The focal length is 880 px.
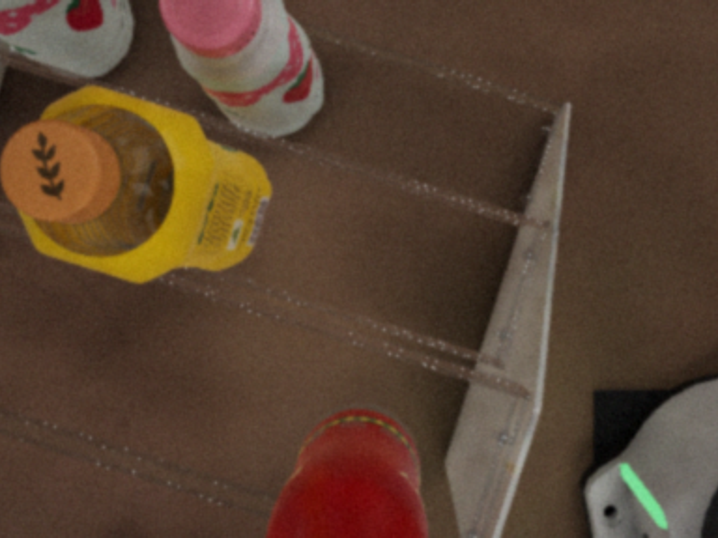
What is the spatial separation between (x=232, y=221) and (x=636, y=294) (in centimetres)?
28.5

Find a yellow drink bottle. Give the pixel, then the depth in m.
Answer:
(219, 215), 0.368 m

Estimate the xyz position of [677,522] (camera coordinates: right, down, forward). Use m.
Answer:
(0.167, 0.133, 0.458)

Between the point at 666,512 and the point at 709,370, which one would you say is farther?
the point at 709,370

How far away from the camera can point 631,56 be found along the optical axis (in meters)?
0.554

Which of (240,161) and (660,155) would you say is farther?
(660,155)

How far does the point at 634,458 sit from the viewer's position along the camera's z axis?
1.732 feet

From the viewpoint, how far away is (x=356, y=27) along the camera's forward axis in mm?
560

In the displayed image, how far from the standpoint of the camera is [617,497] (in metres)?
0.537

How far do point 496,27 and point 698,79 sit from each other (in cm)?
13.2

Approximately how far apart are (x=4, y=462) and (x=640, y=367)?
1.354 feet

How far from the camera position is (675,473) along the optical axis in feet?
1.580

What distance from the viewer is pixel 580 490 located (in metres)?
0.558

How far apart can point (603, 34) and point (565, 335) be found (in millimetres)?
192

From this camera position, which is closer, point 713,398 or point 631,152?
point 713,398

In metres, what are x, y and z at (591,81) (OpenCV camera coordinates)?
(0.148, -0.119, 0.555)

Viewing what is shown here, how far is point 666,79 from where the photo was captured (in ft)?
1.816

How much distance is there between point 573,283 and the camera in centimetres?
55.9
